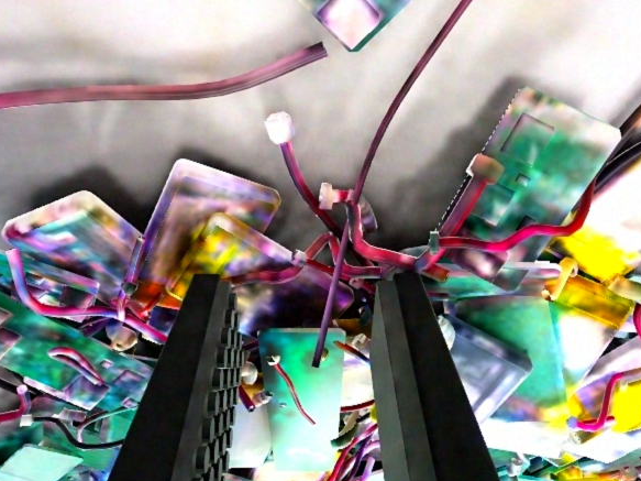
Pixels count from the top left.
### Estimate the distance from the camera to the green circuit board located at column 324, row 401. Round it.
About 0.11 metres

### how far away is the spot at column 234, row 291 from the camera in this shot
Round it.
About 0.10 metres

### Measured from the camera, is the spot at column 46, row 356 farther than the spot at column 499, row 116? True or false?
True

### For this image, determine the depth of the spot at column 87, row 471. Round it.
About 0.16 metres

### how far away is the spot at column 386, row 6 from the camera in this shot
Round it.
About 0.07 metres

